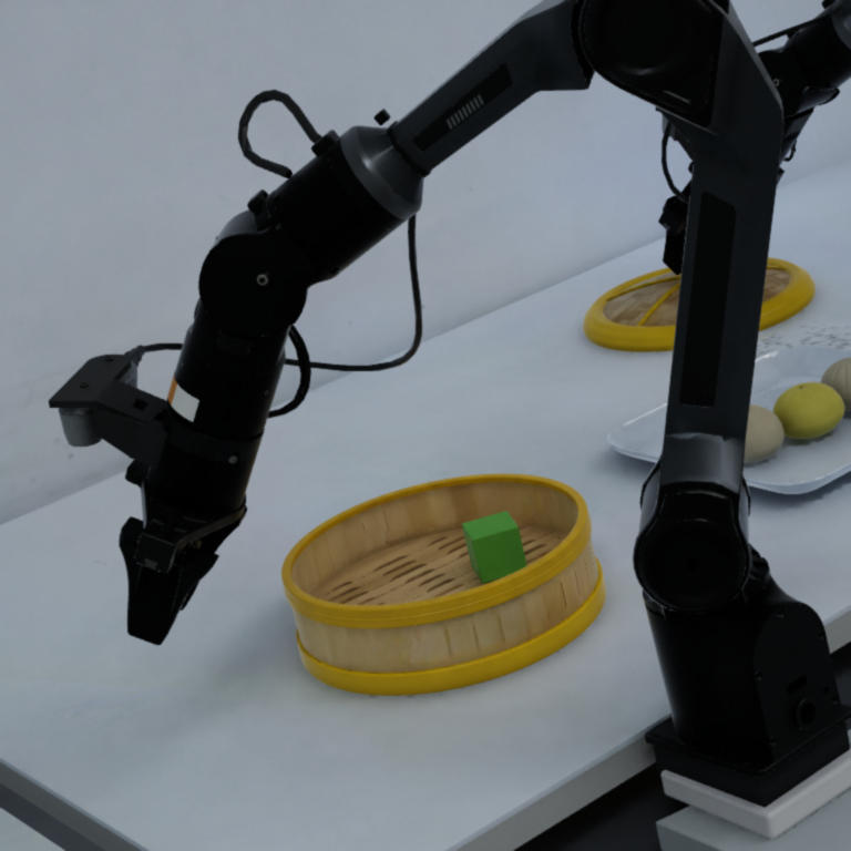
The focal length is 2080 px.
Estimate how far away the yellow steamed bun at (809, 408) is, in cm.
163.4
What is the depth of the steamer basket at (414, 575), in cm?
135.5
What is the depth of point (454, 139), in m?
1.078
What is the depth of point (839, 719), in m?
1.156
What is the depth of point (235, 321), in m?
1.115
